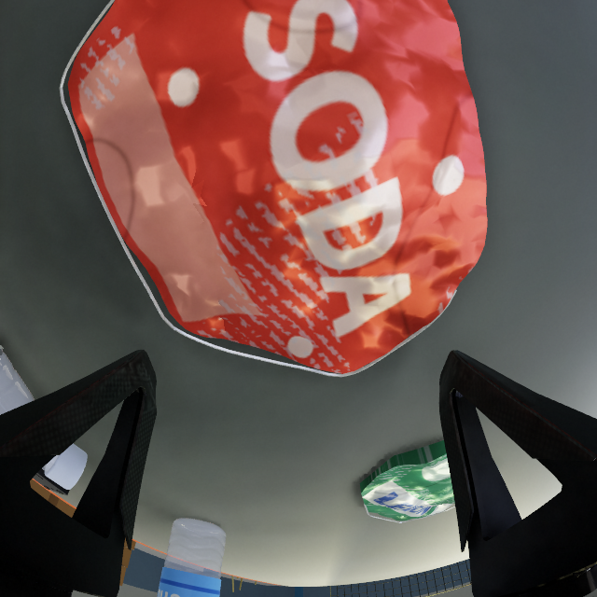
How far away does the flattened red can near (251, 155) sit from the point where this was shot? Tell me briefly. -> Roughly 5.3 cm.
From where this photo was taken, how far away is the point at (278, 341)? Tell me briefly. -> That's 9.4 cm.
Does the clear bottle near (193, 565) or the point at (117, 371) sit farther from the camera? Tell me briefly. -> Looks like the clear bottle near (193, 565).
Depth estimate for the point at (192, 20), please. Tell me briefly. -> The point at (192, 20) sits about 4.1 cm away.
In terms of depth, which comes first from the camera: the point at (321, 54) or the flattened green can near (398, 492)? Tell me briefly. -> Looks like the point at (321, 54).
